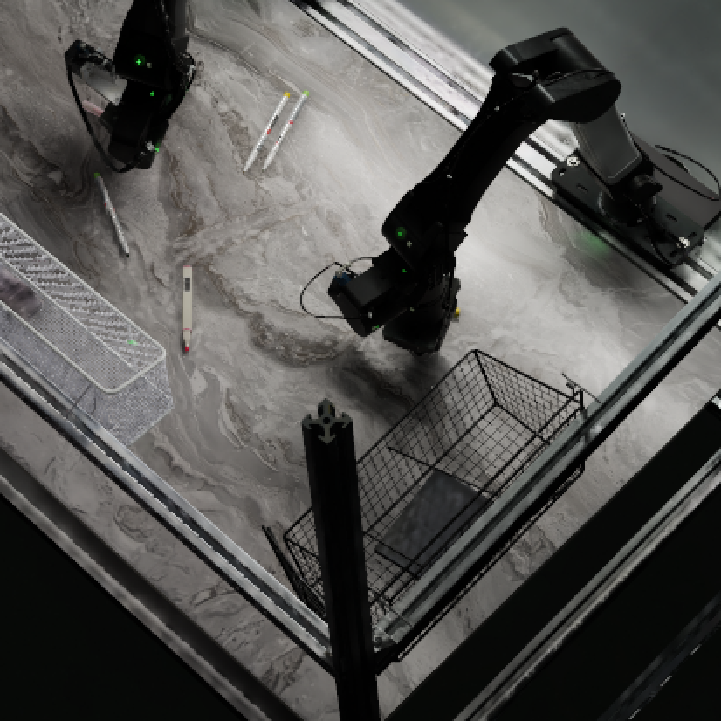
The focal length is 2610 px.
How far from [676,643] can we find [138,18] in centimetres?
119.5

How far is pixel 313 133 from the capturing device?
332.4cm

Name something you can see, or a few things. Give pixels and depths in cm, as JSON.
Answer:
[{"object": "white wire basket", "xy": [23, 329], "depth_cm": 272.2}, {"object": "black wire basket", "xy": [383, 599], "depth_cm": 256.7}]

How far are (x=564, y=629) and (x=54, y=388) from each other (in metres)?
0.709

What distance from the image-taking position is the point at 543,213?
10.673 feet

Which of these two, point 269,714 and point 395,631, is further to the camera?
point 269,714

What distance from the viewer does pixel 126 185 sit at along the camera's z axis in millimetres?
3296

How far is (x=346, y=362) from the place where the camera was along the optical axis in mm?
3161

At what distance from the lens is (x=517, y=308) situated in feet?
10.462

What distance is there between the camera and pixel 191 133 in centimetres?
333.1

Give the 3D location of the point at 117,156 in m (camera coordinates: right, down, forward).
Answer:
(-0.294, -0.247, 3.150)

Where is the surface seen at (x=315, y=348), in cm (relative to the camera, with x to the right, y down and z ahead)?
(-5.5, -1.5, 317.2)

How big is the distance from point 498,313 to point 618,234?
186 millimetres

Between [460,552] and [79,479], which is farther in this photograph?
[79,479]

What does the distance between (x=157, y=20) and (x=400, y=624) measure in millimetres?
866

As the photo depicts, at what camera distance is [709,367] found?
10.303 ft

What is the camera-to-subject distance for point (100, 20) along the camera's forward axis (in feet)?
11.229

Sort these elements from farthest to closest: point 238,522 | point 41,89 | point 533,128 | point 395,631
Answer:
point 41,89
point 238,522
point 533,128
point 395,631
